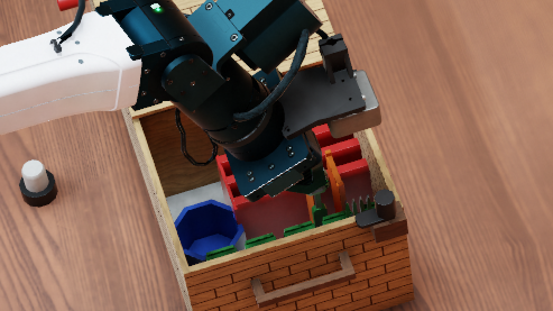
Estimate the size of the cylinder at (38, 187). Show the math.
True size ≈ 4.4 cm
Edge pixels: (29, 160), (44, 205)
Size in the image = √((44 − 29)² + (205 − 160)²) = 47 px
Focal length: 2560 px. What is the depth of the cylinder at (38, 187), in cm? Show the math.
Depth = focal length × true size ÷ size in the image = 2560 × 4.4 ÷ 47 = 239.7 cm
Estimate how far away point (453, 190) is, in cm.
227.6
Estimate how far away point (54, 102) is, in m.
1.858
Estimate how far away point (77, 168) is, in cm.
232.7
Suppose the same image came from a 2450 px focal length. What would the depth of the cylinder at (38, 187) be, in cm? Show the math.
Depth = focal length × true size ÷ size in the image = 2450 × 4.4 ÷ 47 = 229.4 cm
